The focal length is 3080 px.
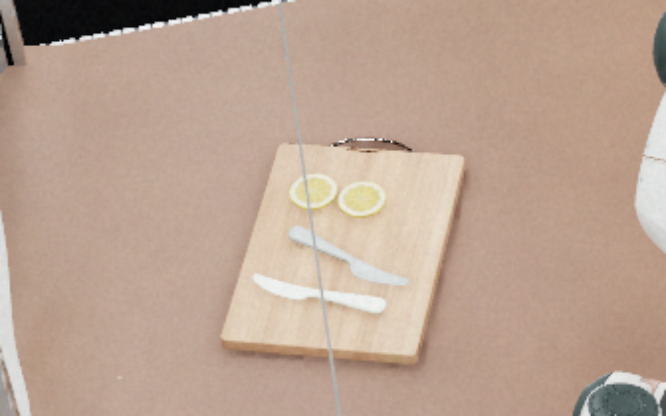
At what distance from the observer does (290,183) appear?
3.84 m

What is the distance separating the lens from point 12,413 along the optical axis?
2761mm

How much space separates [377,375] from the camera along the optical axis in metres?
3.63

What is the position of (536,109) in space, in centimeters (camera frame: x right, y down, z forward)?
(25.8, -12.4, 391.1)

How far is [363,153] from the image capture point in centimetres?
386.2

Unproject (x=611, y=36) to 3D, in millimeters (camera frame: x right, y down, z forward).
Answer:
(360, -222, 3990)

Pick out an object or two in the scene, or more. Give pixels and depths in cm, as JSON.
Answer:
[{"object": "wooden cutting board", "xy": [431, 197], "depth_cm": 379.6}]

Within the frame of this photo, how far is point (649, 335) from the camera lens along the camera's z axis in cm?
362.5

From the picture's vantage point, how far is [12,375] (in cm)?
371.3

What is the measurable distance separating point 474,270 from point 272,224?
0.26 m

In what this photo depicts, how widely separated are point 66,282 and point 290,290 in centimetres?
28.9

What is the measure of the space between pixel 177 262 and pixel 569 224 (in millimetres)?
484

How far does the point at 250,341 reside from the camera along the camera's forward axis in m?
3.66

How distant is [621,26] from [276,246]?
0.57 metres

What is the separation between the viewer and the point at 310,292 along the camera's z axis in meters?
3.70
